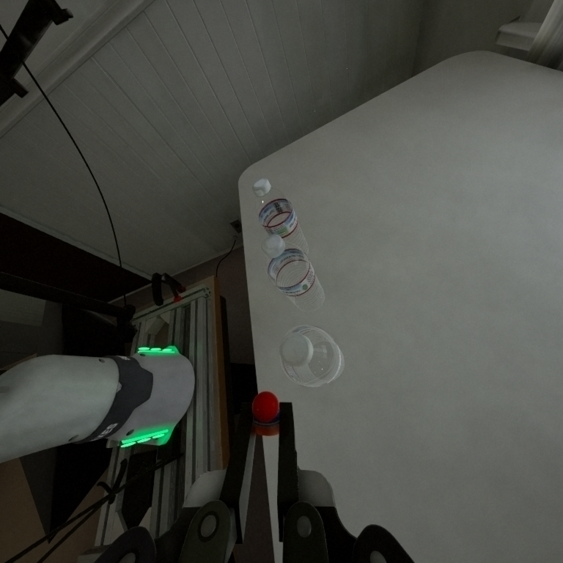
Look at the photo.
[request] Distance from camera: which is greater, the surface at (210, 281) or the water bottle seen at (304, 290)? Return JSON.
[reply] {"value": "surface at (210, 281)"}
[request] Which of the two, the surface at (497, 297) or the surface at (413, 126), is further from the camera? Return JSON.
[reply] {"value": "surface at (413, 126)"}
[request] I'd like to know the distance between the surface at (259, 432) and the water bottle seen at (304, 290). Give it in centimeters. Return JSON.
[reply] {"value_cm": 19}
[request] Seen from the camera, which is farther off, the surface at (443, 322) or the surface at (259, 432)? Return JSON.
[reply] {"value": "surface at (443, 322)"}
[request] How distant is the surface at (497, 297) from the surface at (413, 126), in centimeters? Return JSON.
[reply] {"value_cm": 48}
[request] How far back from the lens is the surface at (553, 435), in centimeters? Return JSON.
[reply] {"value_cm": 21}
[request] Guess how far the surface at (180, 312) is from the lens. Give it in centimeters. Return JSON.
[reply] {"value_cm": 50}
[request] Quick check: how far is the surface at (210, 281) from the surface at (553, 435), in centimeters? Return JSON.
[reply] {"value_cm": 65}
